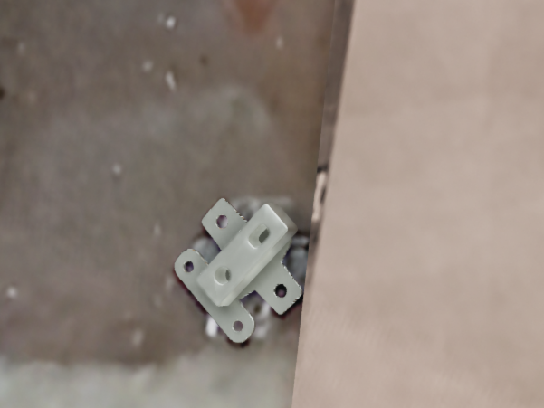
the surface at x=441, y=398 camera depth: 36.6 inches
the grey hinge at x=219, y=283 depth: 39.9 inches
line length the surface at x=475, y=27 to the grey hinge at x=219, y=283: 6.7 inches
